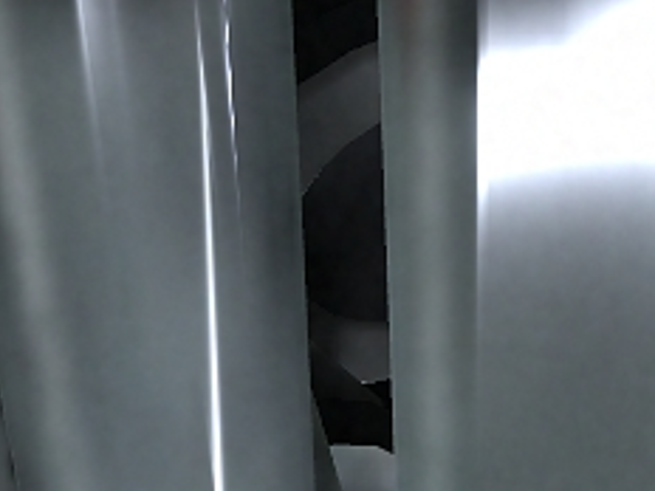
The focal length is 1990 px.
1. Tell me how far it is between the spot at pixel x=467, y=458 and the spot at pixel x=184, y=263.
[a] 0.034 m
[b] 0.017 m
b
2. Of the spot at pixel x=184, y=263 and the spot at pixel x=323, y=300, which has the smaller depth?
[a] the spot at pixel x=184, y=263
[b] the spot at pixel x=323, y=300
a
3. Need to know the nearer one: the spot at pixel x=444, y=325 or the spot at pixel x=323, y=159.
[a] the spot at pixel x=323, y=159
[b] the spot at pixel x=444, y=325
b
